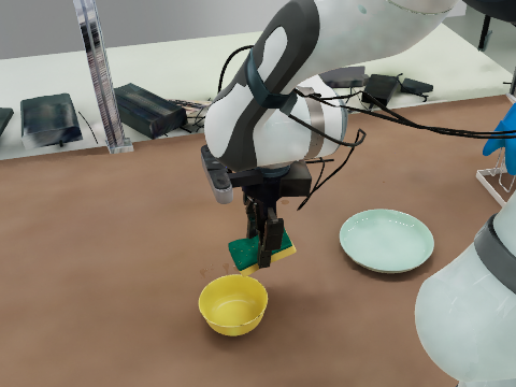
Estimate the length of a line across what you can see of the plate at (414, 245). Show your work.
Real span ~ 18.5 cm
Edges: (339, 241), (434, 241)
Span in the image = 434 - 339 = 95 px
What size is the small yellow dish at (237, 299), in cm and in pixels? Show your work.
Real span ~ 11.9 cm
Edges: (210, 326), (256, 280)
Span in the image = sqrt((256 - 210)**2 + (326 - 280)**2) = 65 px
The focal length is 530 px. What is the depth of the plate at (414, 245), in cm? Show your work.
Distance = focal length * real span / span in the image = 530 * 18.5 / 95 = 103.2 cm
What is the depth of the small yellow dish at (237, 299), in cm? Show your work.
Distance = focal length * real span / span in the image = 530 * 11.9 / 65 = 97.0 cm
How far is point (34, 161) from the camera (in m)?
1.380
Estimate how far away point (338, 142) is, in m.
0.647
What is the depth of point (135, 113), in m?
1.469
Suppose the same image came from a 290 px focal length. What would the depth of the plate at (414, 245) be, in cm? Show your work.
Distance = focal length * real span / span in the image = 290 * 18.5 / 95 = 56.5 cm
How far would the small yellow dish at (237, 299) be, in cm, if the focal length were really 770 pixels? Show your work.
Distance = focal length * real span / span in the image = 770 * 11.9 / 65 = 141.0 cm
